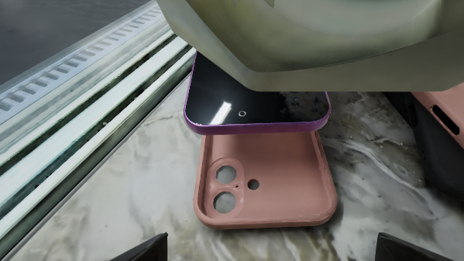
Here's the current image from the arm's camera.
hand lined up w/ the spot at pixel 363,118 to within 4 cm? Answer in JSON.
=> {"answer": false}
How far must I push the gripper forward so the fingertips line up with the spot at pixel 16,238? Measure in cm. Answer in JSON.
=> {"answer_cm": 2.6}
How far must I translate sideways so my jaws align with the spot at pixel 16,238? Measure in cm. Answer in JSON. Use signs: + is left.
=> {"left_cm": 14.1}
